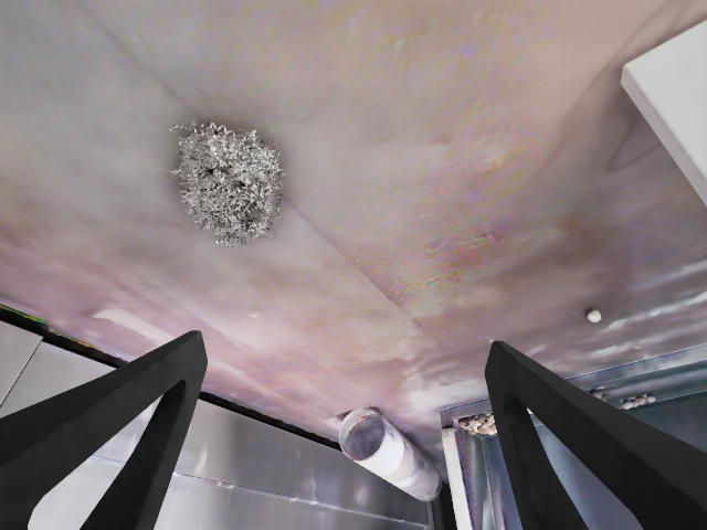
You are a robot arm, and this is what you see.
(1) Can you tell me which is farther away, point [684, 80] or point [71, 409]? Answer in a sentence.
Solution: Point [684, 80] is further.
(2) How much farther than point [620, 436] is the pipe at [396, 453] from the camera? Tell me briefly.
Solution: Close to 39.3 centimeters.
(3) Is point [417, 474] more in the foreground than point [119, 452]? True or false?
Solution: false
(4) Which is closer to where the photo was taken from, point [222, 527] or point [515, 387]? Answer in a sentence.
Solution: Point [515, 387] is nearer.
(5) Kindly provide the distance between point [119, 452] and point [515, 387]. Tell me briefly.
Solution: Around 34.9 centimeters.
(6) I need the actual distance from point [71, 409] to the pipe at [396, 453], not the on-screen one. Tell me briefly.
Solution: roughly 45.5 centimeters
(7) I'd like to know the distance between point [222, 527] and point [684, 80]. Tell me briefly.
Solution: roughly 48.8 centimeters
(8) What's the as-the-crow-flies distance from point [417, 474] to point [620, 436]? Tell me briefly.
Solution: About 53.8 centimeters.
